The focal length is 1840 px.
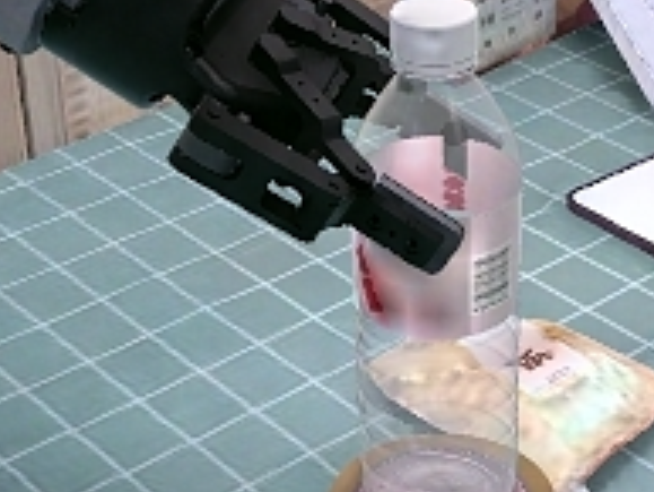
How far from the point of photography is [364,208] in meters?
0.655

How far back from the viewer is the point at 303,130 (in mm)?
660

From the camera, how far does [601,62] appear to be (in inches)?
49.79

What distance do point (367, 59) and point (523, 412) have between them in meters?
0.240

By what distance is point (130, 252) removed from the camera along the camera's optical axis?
1064mm

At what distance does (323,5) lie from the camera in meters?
0.728

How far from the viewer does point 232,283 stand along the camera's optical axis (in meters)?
1.031

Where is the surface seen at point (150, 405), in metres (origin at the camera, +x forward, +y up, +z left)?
(0.934, -0.080, 0.088)

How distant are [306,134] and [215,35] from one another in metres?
0.050

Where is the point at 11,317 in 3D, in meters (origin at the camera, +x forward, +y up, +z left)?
(1.010, -0.039, 0.170)

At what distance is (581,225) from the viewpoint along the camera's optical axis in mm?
1073

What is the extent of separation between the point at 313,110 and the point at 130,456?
298mm

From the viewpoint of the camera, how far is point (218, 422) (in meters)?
0.919
